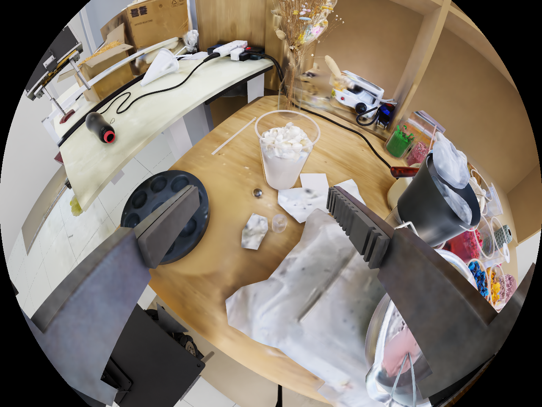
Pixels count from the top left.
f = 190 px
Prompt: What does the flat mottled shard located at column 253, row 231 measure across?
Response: 0.035 m

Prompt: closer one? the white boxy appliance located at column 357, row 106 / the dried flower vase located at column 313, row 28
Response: the dried flower vase

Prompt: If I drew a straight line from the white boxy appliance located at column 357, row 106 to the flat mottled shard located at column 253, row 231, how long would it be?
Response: 0.433 m

